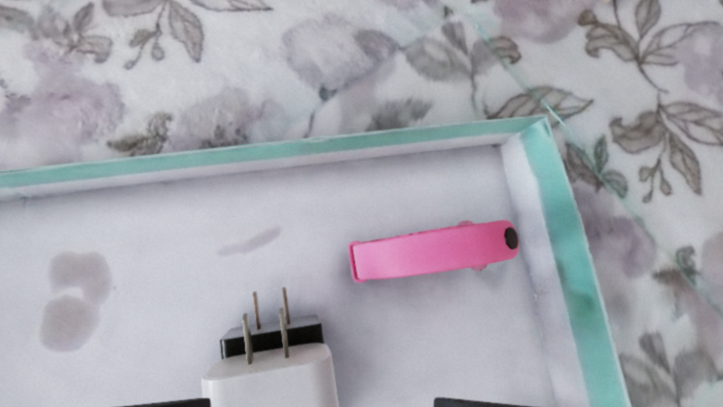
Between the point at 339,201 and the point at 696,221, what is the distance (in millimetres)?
206

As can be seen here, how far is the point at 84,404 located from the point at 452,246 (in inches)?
6.71

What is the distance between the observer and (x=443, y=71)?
0.206 metres

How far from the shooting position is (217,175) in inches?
6.46

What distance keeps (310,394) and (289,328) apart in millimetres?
33

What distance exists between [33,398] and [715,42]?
1.392 feet

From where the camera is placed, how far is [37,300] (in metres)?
0.137

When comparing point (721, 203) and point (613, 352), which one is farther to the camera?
point (721, 203)

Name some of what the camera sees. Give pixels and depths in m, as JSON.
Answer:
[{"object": "black plug charger", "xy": [311, 334], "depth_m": 0.134}, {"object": "pink wristband watch", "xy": [410, 256], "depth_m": 0.131}]

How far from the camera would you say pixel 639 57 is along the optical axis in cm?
23.5

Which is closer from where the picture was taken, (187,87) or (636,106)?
(187,87)

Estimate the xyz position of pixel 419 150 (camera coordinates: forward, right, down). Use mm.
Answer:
(187, 28, -28)

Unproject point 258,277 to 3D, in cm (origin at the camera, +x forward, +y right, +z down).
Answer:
(16.0, -5.1, 3.6)

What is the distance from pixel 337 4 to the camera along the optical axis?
0.652ft

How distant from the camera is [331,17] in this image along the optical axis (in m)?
0.197

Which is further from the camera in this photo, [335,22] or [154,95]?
[335,22]

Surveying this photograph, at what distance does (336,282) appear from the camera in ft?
0.551

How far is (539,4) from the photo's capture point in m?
0.227
